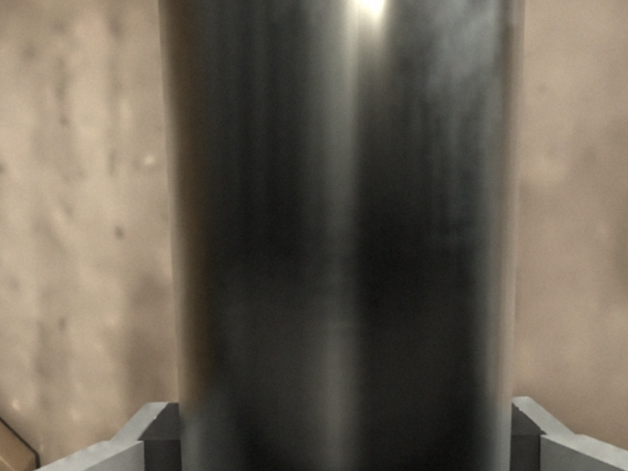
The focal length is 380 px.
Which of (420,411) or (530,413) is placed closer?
(420,411)

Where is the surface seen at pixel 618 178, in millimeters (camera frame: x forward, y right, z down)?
(99, 80, -15)

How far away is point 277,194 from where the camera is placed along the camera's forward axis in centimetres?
3.8

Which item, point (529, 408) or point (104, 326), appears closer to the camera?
point (529, 408)

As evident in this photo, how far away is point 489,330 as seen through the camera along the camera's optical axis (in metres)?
0.044

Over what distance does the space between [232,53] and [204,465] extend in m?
0.048

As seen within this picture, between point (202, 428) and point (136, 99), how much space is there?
87 mm

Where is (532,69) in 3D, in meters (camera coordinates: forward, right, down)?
(0.097, 0.056, -0.043)

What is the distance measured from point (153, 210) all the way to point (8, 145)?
43 millimetres

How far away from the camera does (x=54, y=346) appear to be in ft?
0.357

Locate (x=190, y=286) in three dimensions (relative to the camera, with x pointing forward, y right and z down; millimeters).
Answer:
(46, -15, 6)

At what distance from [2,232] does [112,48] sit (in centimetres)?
5.9

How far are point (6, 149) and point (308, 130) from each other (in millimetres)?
108

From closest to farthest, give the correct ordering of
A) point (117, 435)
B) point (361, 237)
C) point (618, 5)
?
point (361, 237) < point (117, 435) < point (618, 5)

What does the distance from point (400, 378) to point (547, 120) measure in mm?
90

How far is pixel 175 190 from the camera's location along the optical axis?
4.8 centimetres

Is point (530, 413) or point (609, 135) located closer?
point (530, 413)

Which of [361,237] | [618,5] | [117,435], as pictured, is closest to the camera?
[361,237]

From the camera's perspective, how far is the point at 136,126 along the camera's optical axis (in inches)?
4.00

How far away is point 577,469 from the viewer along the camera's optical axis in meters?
0.061

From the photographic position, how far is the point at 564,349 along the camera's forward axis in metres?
0.104

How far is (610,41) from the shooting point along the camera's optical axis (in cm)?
9.5

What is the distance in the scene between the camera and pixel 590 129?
98 millimetres
